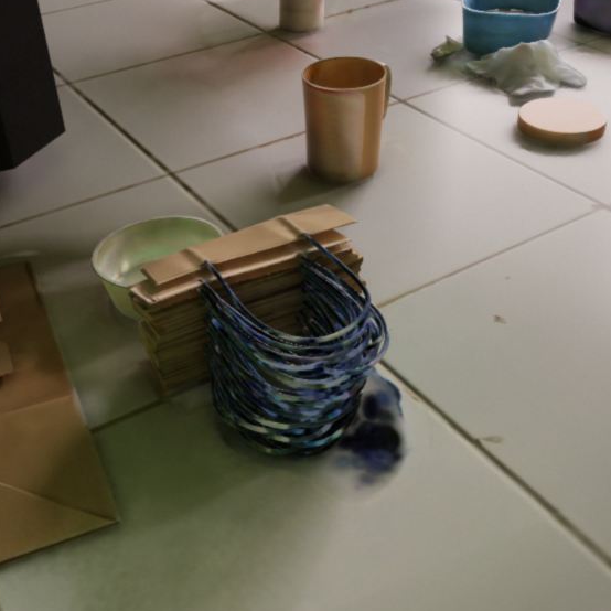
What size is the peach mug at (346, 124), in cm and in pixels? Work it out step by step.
True size ~ 12.8 cm
Edge pixels: (346, 56), (346, 181)
Apparent size = 181 - 56 = 125 px
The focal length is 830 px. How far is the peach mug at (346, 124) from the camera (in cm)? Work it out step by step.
Distance from the camera = focal length * true size / apparent size = 830 * 12.8 / 125 = 85.0 cm
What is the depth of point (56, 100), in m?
0.854
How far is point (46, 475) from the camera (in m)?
0.543
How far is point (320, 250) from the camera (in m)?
0.618
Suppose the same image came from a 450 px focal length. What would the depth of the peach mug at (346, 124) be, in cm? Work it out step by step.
Distance from the camera = focal length * true size / apparent size = 450 * 12.8 / 125 = 46.1 cm
